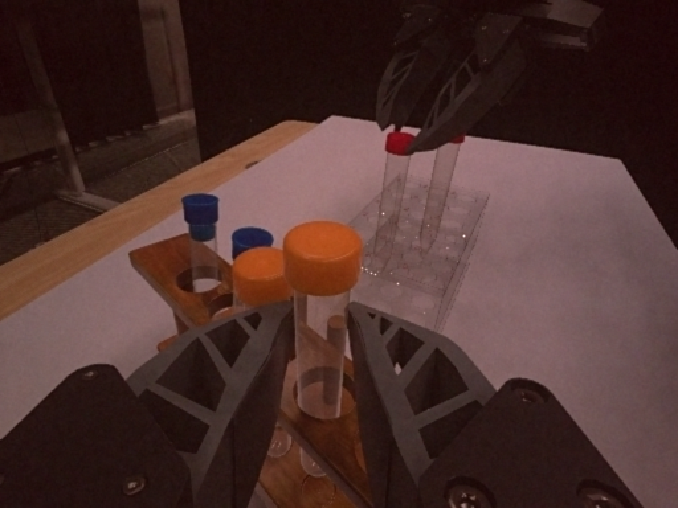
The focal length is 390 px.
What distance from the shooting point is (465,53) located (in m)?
1.295

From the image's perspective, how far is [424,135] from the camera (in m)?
0.251

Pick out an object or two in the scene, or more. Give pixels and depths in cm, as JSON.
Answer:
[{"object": "red capped tube", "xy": [441, 181], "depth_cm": 31.6}, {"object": "blue capped tube", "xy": [200, 252], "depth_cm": 18.6}]

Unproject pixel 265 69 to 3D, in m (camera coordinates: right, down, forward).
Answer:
(-0.307, -0.771, 1.646)

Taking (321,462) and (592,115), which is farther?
(592,115)

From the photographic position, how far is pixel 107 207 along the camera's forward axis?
1585 mm

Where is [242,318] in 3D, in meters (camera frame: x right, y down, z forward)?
(-0.025, 0.017, 0.104)

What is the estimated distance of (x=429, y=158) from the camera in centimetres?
59.5

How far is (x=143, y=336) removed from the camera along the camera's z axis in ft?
0.896

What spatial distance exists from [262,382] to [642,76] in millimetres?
1495

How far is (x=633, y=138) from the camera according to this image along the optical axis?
1235 mm

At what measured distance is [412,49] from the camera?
0.283 meters

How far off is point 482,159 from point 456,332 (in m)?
0.393

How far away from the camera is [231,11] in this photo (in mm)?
1384

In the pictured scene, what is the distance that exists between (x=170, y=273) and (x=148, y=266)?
1.3cm

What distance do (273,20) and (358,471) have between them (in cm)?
172.3

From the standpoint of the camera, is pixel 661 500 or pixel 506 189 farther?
pixel 506 189

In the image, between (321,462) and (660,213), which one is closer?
(321,462)
